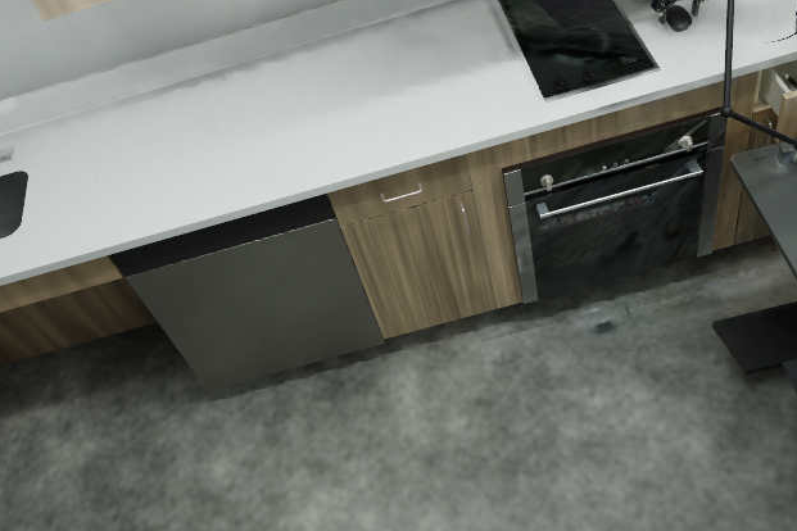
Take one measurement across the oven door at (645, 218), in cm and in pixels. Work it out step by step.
Real span ≈ 59.9 cm
Endpoints: (514, 254), (718, 199)
Span in pixels = √((718 - 514)² + (254 - 199)²) = 211 px
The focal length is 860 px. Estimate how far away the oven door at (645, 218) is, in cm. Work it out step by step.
Depth = focal length × real span / span in pixels = 860 × 59.9 / 211 = 244.1 cm
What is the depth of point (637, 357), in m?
2.636
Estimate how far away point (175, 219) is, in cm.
223.2
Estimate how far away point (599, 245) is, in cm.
253.5
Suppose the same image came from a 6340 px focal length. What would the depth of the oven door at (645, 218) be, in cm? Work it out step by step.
Depth = focal length × real span / span in pixels = 6340 × 59.9 / 211 = 1799.8 cm
